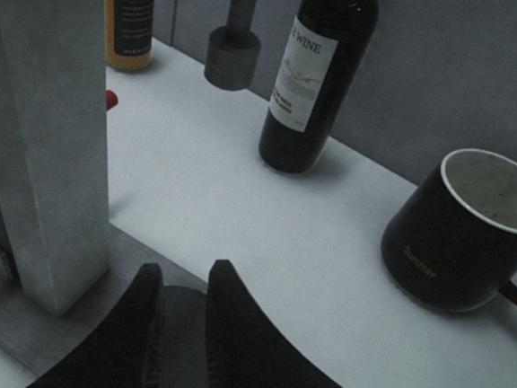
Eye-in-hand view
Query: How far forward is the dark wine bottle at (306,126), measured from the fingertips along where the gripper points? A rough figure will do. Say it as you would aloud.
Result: twenty-eight centimetres
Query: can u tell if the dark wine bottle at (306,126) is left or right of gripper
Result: right
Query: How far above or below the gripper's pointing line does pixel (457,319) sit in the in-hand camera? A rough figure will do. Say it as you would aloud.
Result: sixteen centimetres down
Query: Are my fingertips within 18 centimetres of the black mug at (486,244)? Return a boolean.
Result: false
